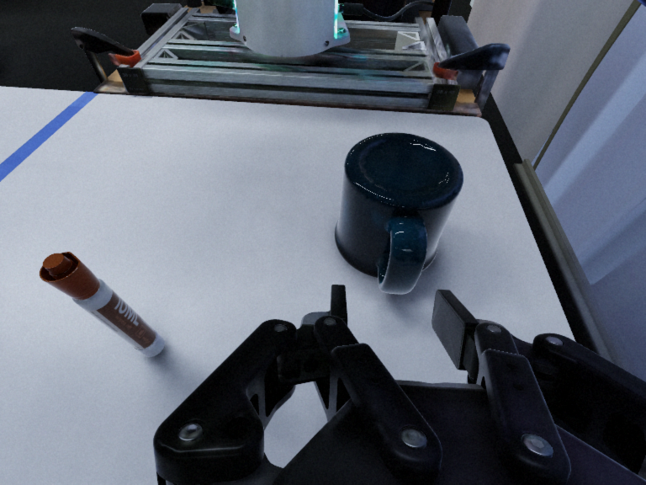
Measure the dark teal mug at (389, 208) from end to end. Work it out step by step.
Physical span ≈ 13.0 cm
Endpoints: (365, 273), (418, 135)
Span in the image = √((418 − 365)² + (273 − 135)²) = 148 px
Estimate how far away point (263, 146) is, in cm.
41.8
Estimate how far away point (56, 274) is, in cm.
15.8
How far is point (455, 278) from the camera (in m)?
0.29
